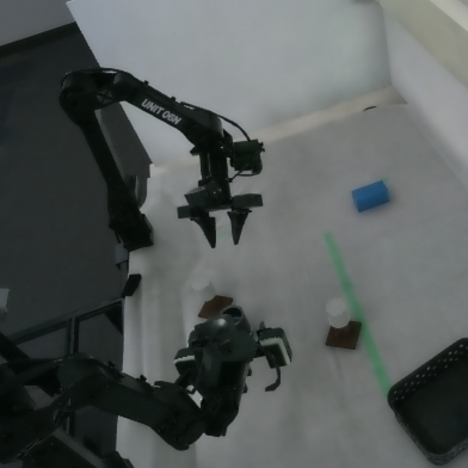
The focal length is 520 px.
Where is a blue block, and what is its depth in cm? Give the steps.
Position in the image: (371, 198)
Edge pixels: (353, 202), (387, 190)
Span in the image = sqrt((387 - 353)**2 + (202 - 190)**2) = 36 px
Actual span ~ 8.7 cm
Distance from the camera = focal length * actual span / span in the image = 520 * 8.7 / 36 = 125.7 cm
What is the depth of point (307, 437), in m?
0.908
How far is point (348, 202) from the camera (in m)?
1.298
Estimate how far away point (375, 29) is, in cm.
150.3
